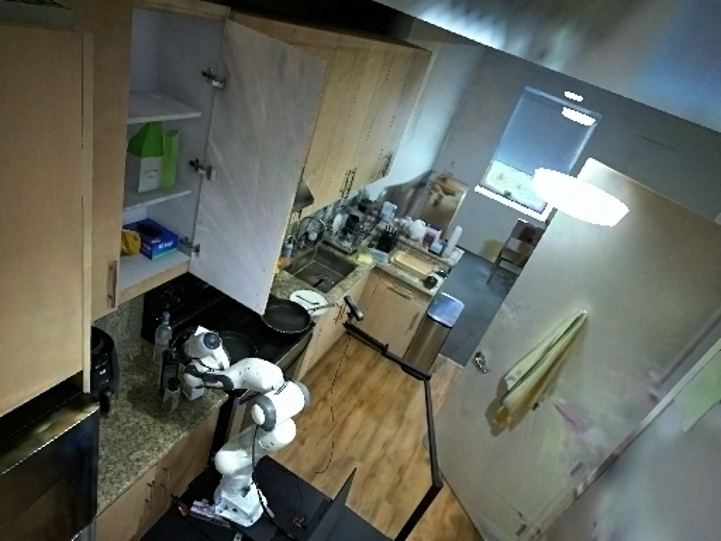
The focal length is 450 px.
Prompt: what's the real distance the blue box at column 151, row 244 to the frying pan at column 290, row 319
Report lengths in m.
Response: 1.10 m

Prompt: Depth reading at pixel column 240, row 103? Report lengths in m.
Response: 1.58 m

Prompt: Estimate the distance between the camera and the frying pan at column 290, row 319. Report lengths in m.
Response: 2.77 m

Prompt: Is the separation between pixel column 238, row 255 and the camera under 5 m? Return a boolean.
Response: True

